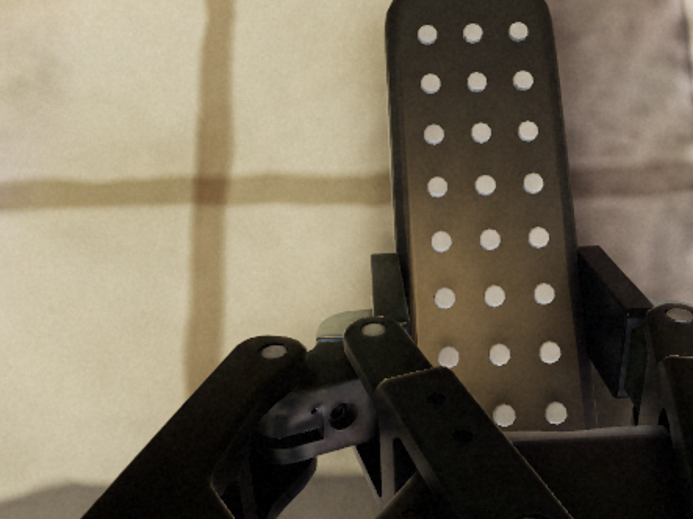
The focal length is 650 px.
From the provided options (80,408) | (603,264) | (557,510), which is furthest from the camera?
(80,408)

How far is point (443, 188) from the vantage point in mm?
161

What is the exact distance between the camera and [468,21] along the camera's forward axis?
0.172m

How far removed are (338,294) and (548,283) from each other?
5.5 cm

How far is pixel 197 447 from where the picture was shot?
9.4cm

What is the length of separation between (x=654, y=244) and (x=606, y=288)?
0.147 ft

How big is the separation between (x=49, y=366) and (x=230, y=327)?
4.7 centimetres

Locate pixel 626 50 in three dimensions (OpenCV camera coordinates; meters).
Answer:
(0.081, -0.061, 0.185)

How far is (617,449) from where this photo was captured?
9.2cm

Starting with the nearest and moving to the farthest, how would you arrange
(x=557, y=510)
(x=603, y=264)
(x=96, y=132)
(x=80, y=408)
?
(x=557, y=510) < (x=603, y=264) < (x=80, y=408) < (x=96, y=132)

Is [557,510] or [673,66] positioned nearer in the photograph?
[557,510]

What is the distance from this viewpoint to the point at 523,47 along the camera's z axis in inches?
6.67

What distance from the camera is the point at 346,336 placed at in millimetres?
121

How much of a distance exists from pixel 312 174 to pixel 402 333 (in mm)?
80

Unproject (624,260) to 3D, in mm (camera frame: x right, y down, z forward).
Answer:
(76, 0, 174)

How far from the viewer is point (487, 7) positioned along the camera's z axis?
172 millimetres

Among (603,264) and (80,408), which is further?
(80,408)

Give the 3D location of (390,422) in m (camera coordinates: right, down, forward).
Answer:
(0.007, 0.025, 0.099)

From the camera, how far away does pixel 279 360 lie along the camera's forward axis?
114 mm

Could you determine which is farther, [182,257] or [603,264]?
[182,257]

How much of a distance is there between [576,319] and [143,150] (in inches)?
5.06

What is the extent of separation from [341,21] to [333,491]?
13.6cm

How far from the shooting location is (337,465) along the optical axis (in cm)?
16.7
